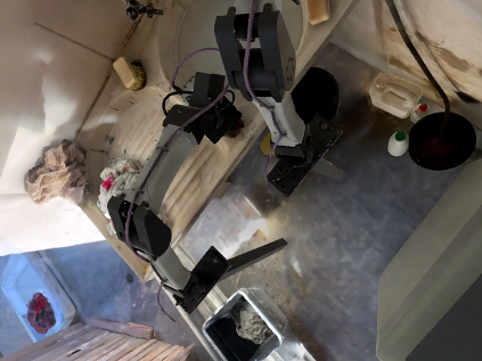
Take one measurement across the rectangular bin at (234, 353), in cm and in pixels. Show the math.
Physical size ≈ 37.7 cm
Edges: (217, 352), (274, 305)
Size in pixels = √((274 − 217)² + (352 − 305)²) = 74 px
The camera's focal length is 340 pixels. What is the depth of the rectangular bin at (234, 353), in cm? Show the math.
Depth = focal length × physical size ÷ size in pixels = 340 × 37.7 ÷ 74 = 173.2 cm
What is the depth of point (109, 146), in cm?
126.5
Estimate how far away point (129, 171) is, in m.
1.12
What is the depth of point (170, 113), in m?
0.69
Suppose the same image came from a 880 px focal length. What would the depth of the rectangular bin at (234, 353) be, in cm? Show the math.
Depth = focal length × physical size ÷ size in pixels = 880 × 37.7 ÷ 74 = 448.3 cm
